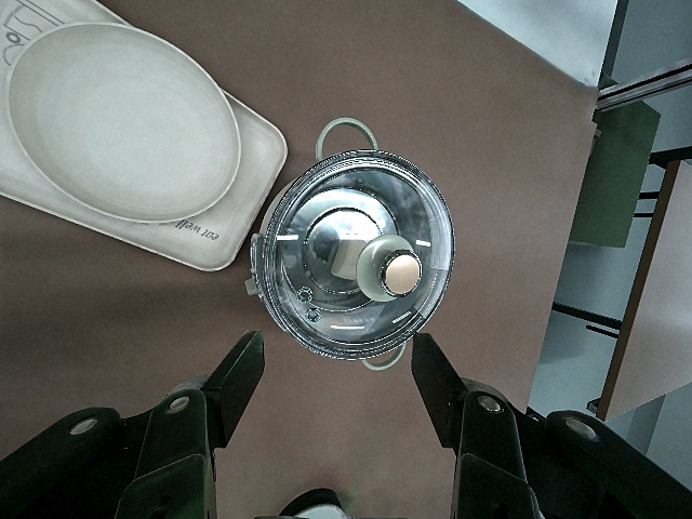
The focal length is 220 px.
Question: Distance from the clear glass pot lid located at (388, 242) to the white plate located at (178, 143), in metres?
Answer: 0.285 m

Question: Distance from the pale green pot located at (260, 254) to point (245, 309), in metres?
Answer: 0.156 m

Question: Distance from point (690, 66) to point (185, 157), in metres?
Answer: 0.931 m

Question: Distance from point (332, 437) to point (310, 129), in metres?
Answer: 0.563 m

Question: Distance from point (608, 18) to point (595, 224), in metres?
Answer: 0.572 m

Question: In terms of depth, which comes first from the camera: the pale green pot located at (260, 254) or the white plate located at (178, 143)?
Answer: the pale green pot

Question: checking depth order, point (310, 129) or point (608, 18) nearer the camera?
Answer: point (310, 129)

